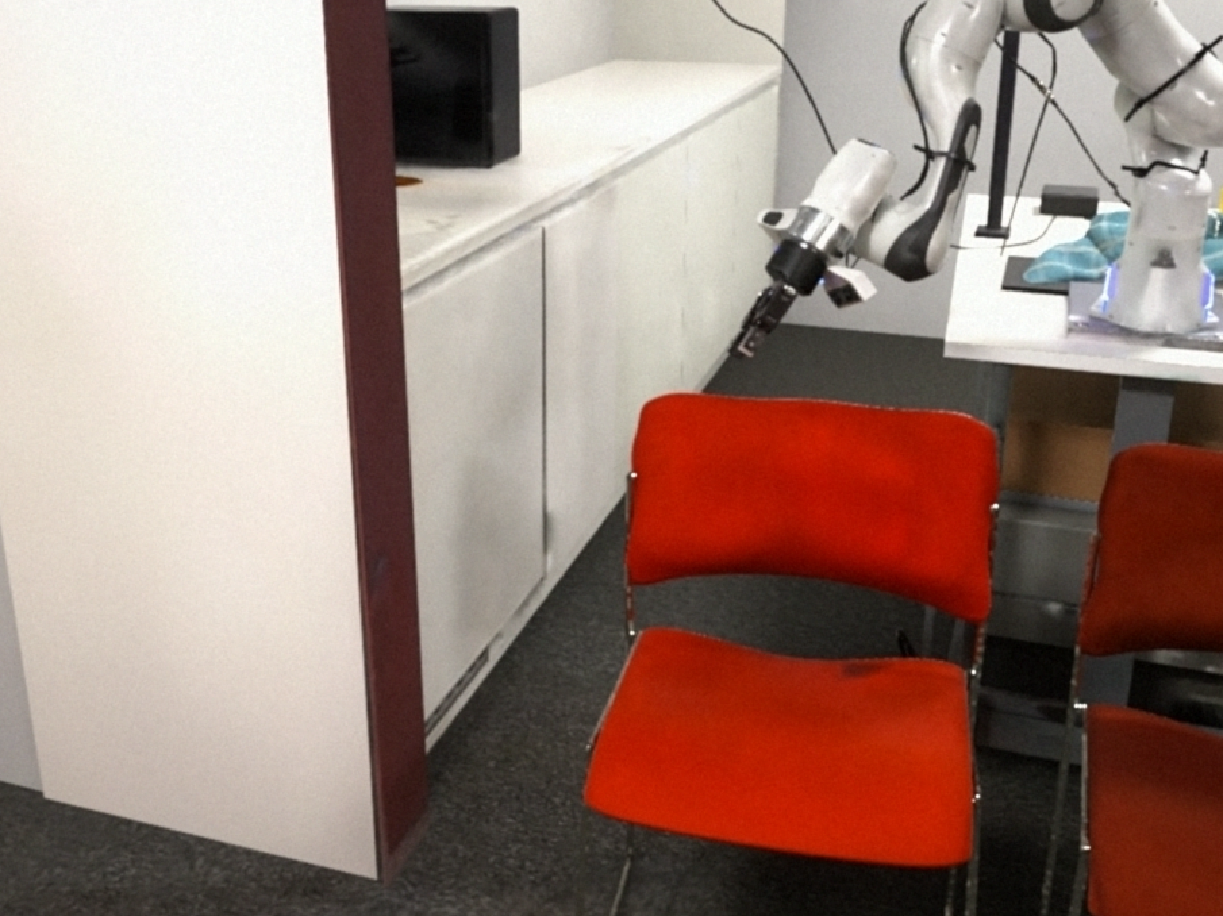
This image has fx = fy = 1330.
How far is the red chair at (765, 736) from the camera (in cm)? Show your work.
Actual size ≈ 44.4 cm
Edges: (596, 727), (974, 749)
Size in pixels = √((974 − 596)² + (749 − 727)²) = 379 px
Depth = focal length × actual size / size in pixels = 1330 × 44.4 / 379 = 155.8 cm
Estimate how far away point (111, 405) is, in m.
1.89
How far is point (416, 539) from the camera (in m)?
2.05
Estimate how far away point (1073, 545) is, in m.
2.22
